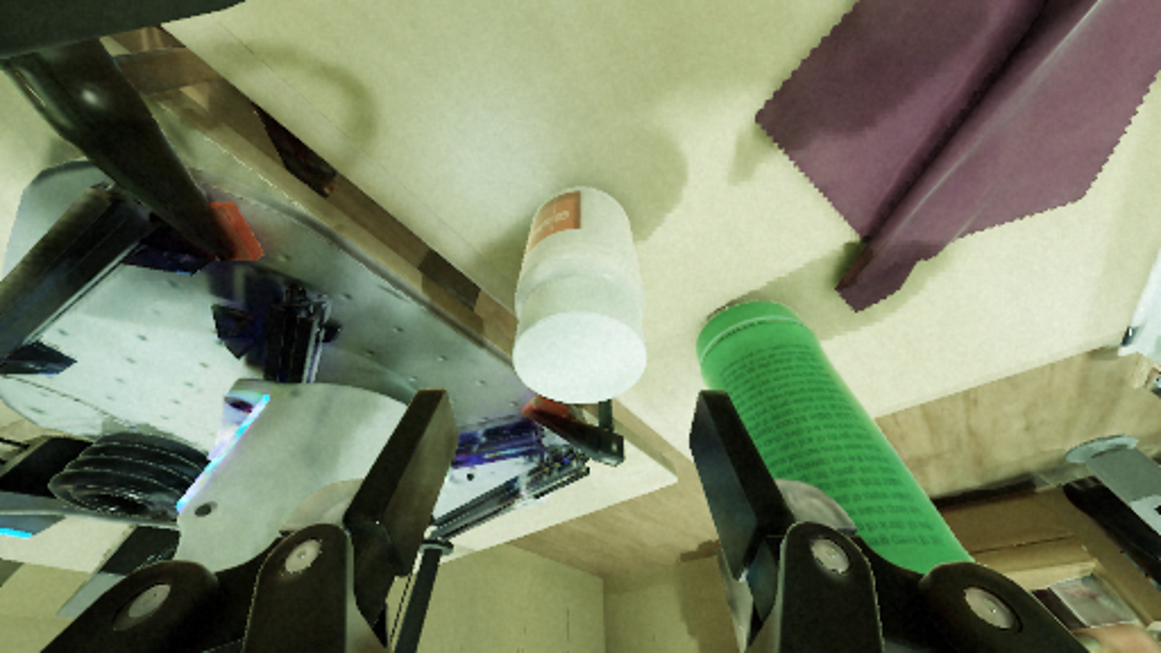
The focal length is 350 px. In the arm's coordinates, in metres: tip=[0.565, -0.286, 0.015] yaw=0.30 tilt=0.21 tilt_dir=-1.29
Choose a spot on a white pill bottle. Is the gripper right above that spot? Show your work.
White pill bottle: pixel (590, 243)
Where the gripper would land: (573, 365)
Gap right in the image: about 0.006 m
Gap up in the image: about 0.026 m
Image right, in the arm's axes = (cos(yaw), sin(yaw)) = (cos(0.30), sin(0.30)) = (0.955, 0.296)
Image up, in the arm's axes = (-sin(yaw), cos(yaw)) = (-0.296, 0.955)
Move = gap right * image right + gap up * image up = 0.006 * (0.955, 0.296) + 0.026 * (-0.296, 0.955) = (-0.002, 0.027) m
New position = tip + move = (0.565, -0.286) + (-0.002, 0.027) = (0.563, -0.259) m
Distance to move = sqrt((-0.002)^2 + 0.027^2) = 0.027 m
Lined up (within 0.02 m)? 0.027 >= 0.02, so no
